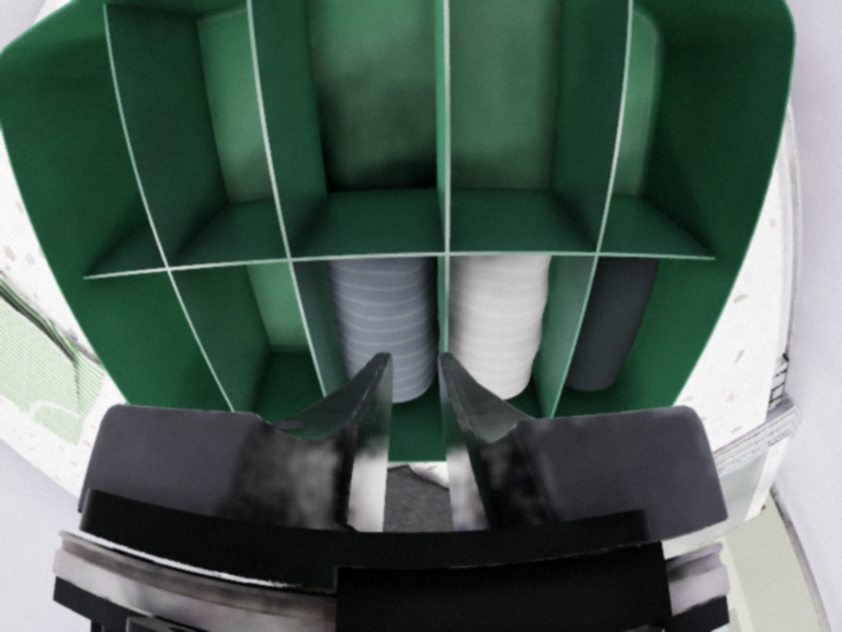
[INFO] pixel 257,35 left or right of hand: left
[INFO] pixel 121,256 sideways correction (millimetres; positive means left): 149
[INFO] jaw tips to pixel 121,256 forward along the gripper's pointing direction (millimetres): 47
